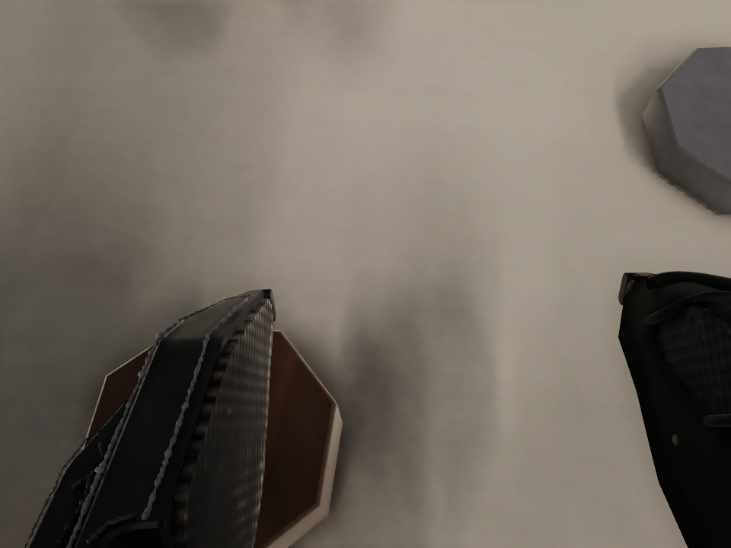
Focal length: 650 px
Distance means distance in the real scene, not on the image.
* **the point at (315, 267) to the point at (458, 528) straight line:** 6.5 centimetres
* **camera depth of the point at (684, 119):** 15.4 centimetres
* **the point at (458, 528) depth from viewpoint:** 12.8 centimetres
* **the point at (545, 96) vs the point at (663, 469) depth delta:** 8.6 centimetres
* **sensor-to-point at (422, 48) distance:** 18.3 centimetres
